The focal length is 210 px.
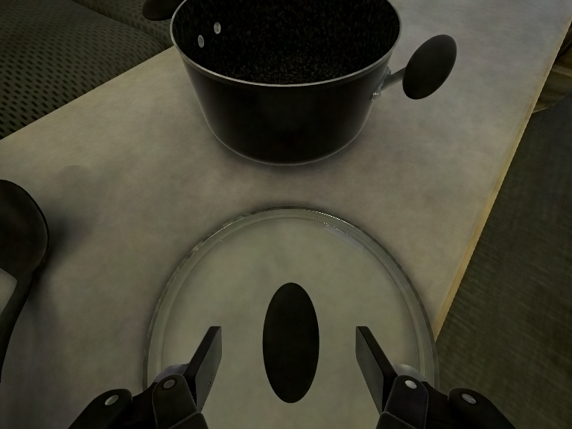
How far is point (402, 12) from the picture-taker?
0.439 m

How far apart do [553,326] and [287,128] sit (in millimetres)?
906

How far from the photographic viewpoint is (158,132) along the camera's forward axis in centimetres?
29.4

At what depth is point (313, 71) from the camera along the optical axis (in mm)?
343

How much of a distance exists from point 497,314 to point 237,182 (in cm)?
79.5

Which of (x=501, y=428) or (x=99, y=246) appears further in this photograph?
(x=99, y=246)

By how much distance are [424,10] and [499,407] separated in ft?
2.999

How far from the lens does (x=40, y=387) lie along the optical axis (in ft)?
0.563

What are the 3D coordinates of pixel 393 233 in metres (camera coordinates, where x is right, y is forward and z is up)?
(0.116, 0.228, -0.020)

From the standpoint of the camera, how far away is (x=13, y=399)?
0.169 m

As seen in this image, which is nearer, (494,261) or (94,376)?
(94,376)

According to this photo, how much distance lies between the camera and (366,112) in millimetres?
231

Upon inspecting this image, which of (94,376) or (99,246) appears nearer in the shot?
(94,376)

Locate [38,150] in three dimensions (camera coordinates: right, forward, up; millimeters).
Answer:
(-330, 282, 86)

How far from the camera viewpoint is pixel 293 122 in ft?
0.634

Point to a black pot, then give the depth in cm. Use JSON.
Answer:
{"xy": [288, 53], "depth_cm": 34.0}

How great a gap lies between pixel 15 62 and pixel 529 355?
1.290m

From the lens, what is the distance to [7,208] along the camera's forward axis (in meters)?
0.216
